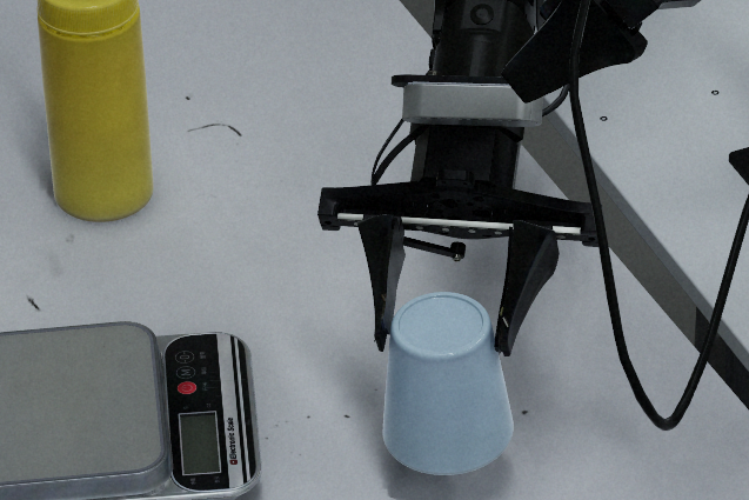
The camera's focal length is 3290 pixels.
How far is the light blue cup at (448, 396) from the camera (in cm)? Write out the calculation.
True size ≈ 10.3 cm
Opposite edges: (448, 292), (448, 475)
Size in pixels = 475 - 292 = 183 px
Depth = focal length · true size / size in pixels = 3290 · 10.3 / 183 = 185.2 cm
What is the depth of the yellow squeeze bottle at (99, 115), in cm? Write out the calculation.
True size ≈ 6.4 cm
Opposite edges: (45, 121), (148, 111)
Size in pixels = √((148 - 45)² + (121 - 111)²) = 103 px
Depth = focal length · true size / size in pixels = 3290 · 6.4 / 103 = 204.4 cm
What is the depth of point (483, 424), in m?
1.838
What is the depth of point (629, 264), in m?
3.228
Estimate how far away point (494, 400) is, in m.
1.838
